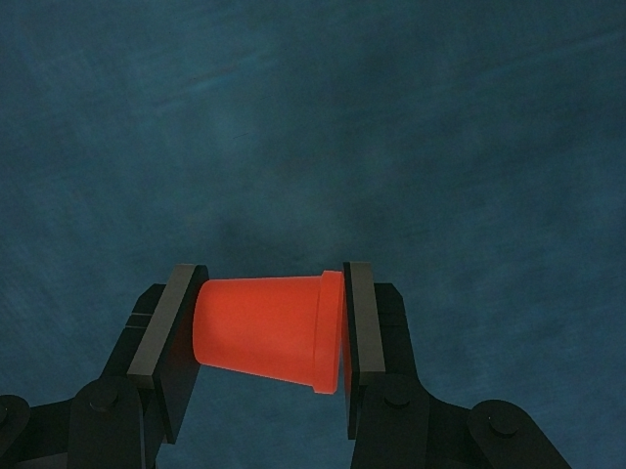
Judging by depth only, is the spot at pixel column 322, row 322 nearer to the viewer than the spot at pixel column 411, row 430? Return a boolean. false
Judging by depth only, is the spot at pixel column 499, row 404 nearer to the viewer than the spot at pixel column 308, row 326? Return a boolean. true
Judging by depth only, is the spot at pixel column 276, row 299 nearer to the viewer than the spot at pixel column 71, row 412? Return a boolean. false
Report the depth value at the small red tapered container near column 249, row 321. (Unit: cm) about 13.6cm
